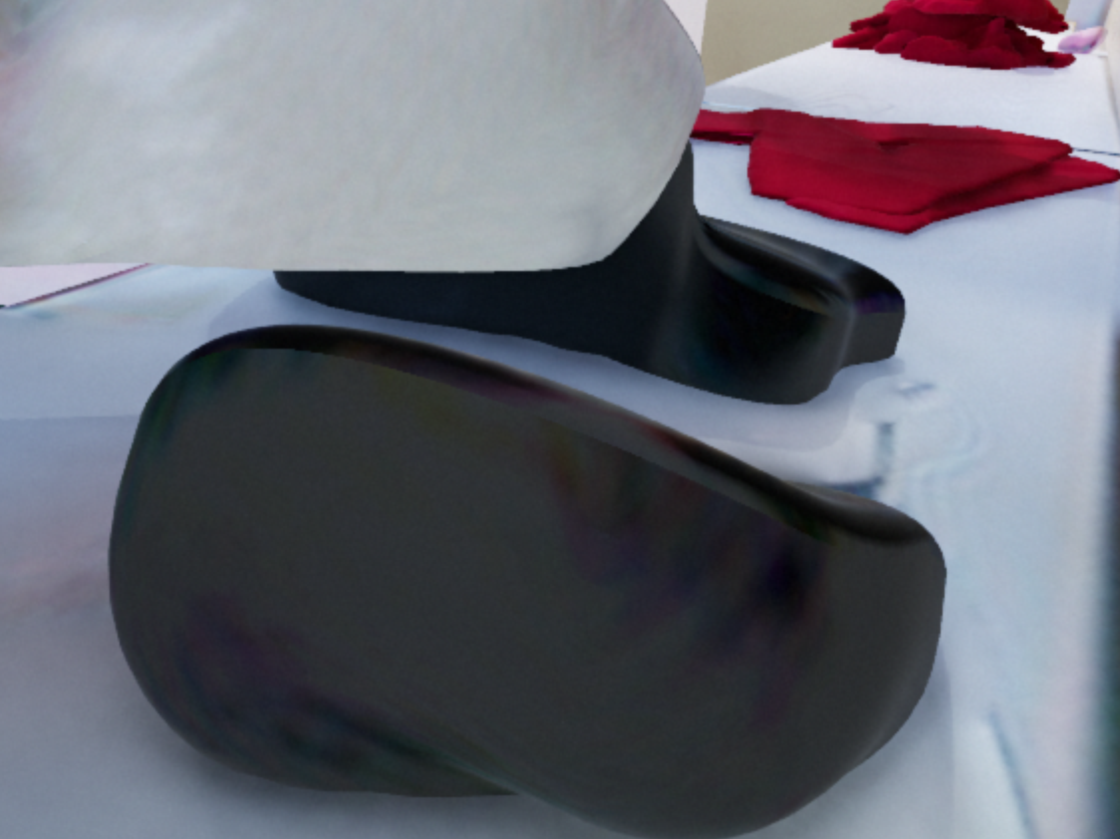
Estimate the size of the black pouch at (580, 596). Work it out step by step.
Real size ~ 15.5 cm
Edges: (111, 524), (936, 651)
Apparent size = sqrt((936 - 111)**2 + (651 - 524)**2) = 835 px
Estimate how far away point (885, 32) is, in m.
1.405
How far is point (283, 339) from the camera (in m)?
0.167
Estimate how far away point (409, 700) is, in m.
0.156
